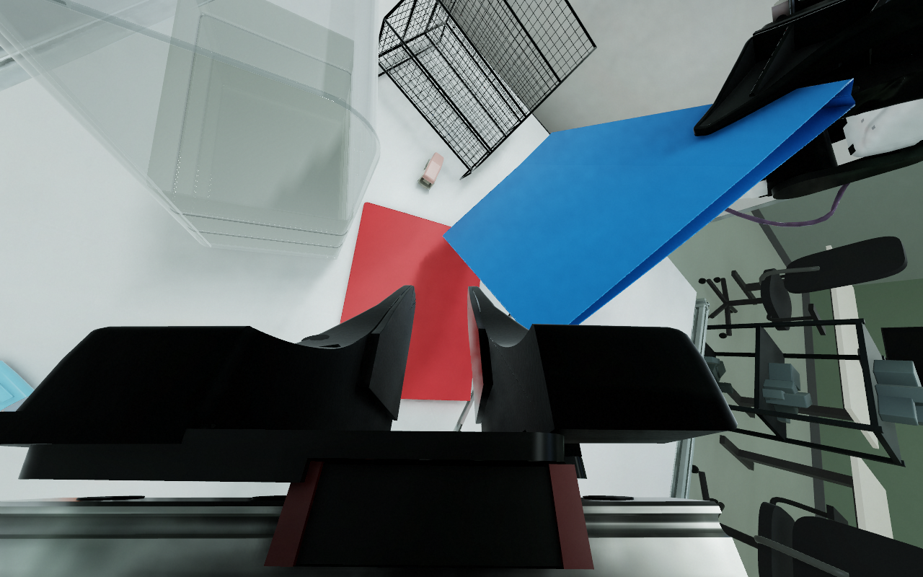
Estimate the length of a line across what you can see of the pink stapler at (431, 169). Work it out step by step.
Real span ≈ 6.8 cm
Edge pixels: (423, 187), (439, 154)
Apparent span = √((439 − 423)² + (187 − 154)²) = 37 px
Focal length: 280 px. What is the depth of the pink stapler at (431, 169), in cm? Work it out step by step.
Depth = focal length × real span ÷ apparent span = 280 × 6.8 ÷ 37 = 51.5 cm
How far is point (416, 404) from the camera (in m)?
0.470
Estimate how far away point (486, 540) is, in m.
0.025
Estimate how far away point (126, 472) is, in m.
0.027
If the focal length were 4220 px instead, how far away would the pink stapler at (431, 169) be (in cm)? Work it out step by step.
Depth = focal length × real span ÷ apparent span = 4220 × 6.8 ÷ 37 = 775.6 cm
